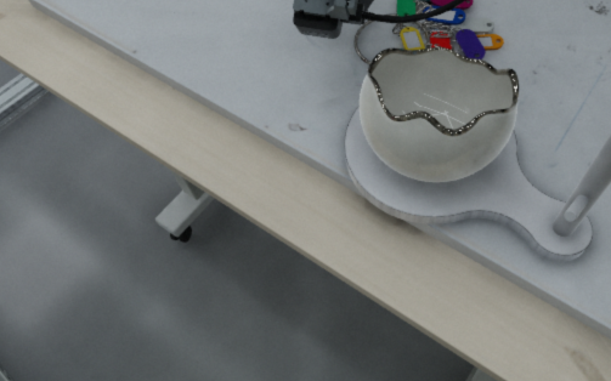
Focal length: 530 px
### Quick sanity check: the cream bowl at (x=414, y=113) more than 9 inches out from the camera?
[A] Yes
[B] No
A

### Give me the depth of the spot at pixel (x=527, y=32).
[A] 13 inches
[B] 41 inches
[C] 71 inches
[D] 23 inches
D

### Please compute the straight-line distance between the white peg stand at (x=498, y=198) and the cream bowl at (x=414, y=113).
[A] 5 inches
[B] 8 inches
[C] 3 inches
A

